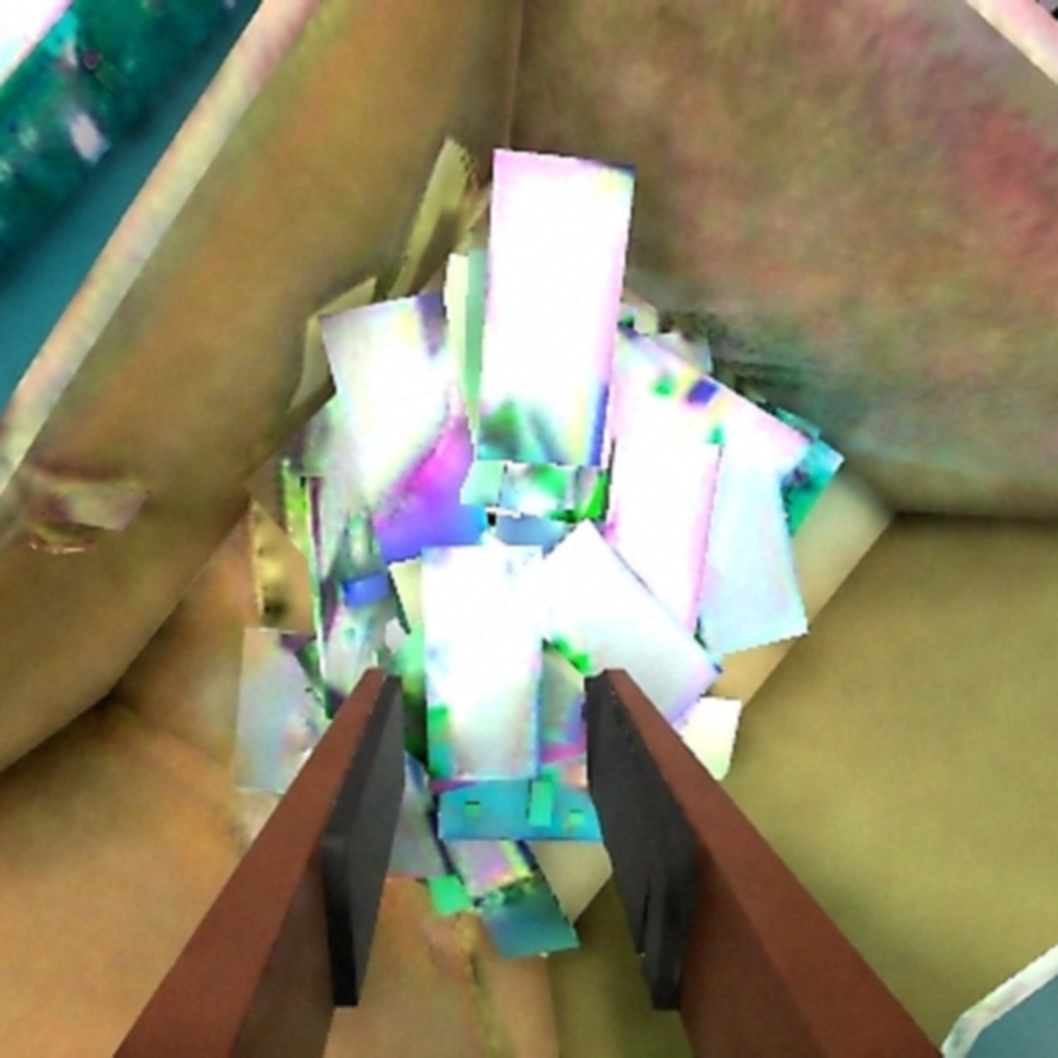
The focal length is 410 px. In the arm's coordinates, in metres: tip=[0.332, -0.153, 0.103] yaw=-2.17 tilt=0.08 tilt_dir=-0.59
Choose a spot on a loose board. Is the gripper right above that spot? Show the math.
Loose board: pixel (475, 714)
Where the gripper would land: (492, 696)
Error right in the image: about -0.004 m
Error up in the image: about -0.004 m
Image right, in the arm's axes = (cos(yaw), sin(yaw)) = (cos(-2.17), sin(-2.17)) = (-0.564, -0.826)
Image up, in the arm's axes = (-sin(yaw), cos(yaw)) = (0.826, -0.564)
Move = error right * image right + error up * image up = -0.004 * (-0.564, -0.826) + (-0.004) * (0.826, -0.564) = (-0.001, 0.006) m
Goal = tip + move = (0.332, -0.153) + (-0.001, 0.006) = (0.331, -0.147) m
Length of the move = sqrt((-0.001)^2 + 0.006^2) = 0.006 m
Lined up (within 0.02 m)? 0.006 < 0.02, so yes
